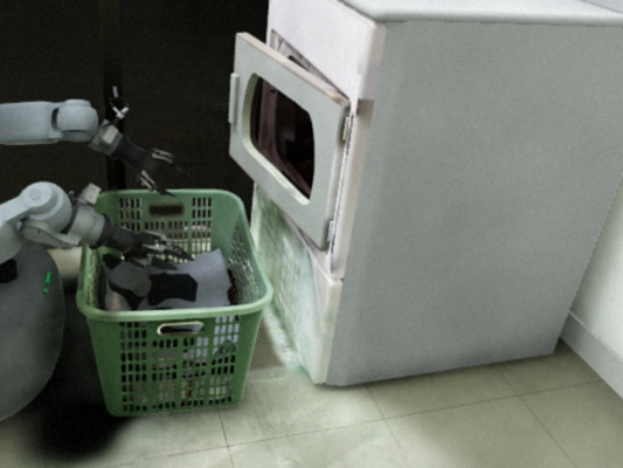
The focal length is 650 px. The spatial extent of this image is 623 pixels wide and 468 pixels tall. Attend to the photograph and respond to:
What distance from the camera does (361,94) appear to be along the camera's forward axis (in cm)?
124.6

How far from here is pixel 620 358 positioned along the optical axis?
5.721ft

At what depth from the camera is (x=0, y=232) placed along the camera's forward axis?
1110mm

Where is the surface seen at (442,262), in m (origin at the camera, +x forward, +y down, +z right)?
(1.523, 0.067, 0.304)

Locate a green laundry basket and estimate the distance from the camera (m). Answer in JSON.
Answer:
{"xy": [87, 290], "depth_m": 1.399}

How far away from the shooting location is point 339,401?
160.5cm

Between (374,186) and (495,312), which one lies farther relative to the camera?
(495,312)

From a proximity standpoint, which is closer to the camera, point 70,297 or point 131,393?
point 131,393

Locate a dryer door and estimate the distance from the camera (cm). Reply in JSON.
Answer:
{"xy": [297, 158], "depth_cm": 155.6}

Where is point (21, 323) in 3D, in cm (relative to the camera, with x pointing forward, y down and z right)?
(133.4, 18.7, -60.6)

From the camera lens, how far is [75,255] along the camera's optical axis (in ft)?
6.613

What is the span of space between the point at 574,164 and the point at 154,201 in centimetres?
105.4

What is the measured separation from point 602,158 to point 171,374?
3.601 ft

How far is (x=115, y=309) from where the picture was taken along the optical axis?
158.0 centimetres

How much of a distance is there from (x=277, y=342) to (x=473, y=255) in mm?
581

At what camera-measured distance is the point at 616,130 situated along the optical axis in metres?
1.492

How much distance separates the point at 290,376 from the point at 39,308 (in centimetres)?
63.6

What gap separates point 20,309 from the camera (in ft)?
4.447

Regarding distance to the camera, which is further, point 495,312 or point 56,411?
point 495,312
